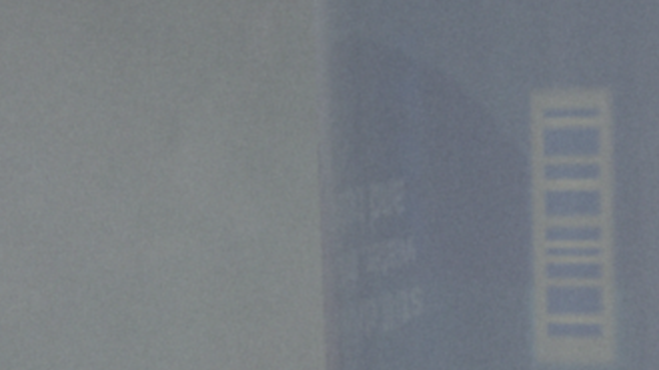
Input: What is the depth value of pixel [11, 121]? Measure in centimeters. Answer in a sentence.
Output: The distance from the camera to pixel [11, 121] is 63.8 centimeters.
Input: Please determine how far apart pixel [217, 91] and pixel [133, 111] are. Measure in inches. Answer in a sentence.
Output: The direct distance between pixel [217, 91] and pixel [133, 111] works out to 2.1 inches.
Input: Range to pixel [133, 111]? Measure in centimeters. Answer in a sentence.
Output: The camera is separated from pixel [133, 111] by 68.6 centimeters.
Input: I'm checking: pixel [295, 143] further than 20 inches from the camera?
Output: yes
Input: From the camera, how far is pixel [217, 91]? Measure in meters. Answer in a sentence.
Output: Pixel [217, 91] has a depth from the camera of 0.723 meters.
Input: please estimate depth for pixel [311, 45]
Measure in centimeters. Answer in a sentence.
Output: Seen from the camera, pixel [311, 45] lies at a depth of 77.0 centimeters.
